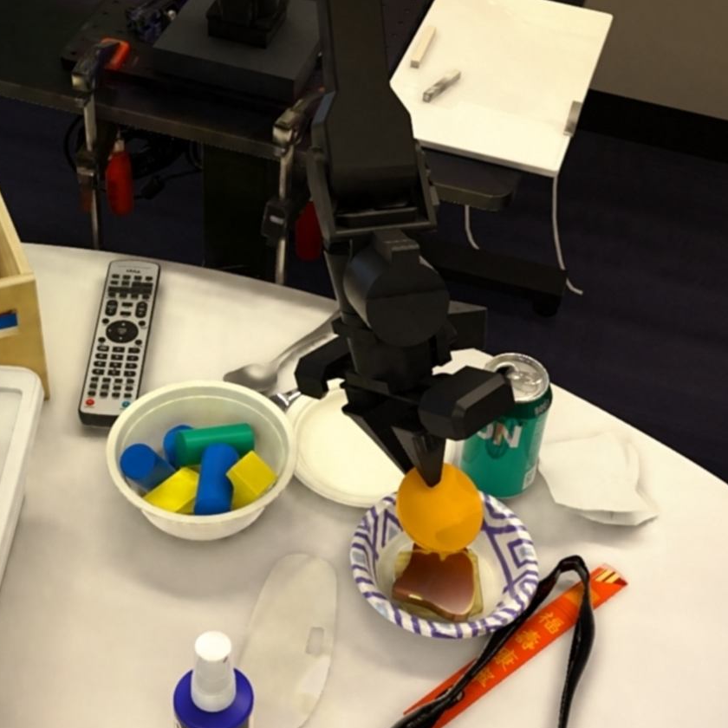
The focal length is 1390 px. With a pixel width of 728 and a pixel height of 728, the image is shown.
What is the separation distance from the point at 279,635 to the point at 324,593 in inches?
2.12

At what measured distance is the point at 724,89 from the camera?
108.41 inches

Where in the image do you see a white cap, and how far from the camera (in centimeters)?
(211, 666), 83.2 centimeters

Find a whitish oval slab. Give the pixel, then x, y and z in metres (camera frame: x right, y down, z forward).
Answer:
[265, 661], at (-0.075, 0.226, 1.055)

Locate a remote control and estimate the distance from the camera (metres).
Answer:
(125, 319), 1.282 metres

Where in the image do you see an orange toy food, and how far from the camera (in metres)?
[432,510], 1.052 metres

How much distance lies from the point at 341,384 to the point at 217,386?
0.165 meters

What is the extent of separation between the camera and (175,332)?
4.286 ft

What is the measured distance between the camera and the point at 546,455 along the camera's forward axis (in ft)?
3.974

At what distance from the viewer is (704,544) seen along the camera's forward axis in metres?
1.171

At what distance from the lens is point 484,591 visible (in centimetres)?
111.4

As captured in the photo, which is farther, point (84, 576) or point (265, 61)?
point (265, 61)

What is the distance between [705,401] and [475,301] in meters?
0.444

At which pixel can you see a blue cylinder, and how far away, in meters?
(140, 464), 1.103 meters

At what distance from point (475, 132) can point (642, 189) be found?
5.071 feet

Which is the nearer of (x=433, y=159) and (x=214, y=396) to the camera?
(x=214, y=396)

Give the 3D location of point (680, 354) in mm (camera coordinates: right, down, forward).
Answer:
(557, -16, 2438)

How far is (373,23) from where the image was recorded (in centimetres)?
94.2

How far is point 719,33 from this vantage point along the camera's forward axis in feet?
8.785

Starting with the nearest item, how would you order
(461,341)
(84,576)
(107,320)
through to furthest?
(461,341), (84,576), (107,320)

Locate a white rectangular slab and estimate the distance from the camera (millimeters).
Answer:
(514,90), 1357 millimeters

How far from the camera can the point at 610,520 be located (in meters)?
1.159

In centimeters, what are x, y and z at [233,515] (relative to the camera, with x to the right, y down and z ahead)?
(-10.1, 11.7, 108.0)
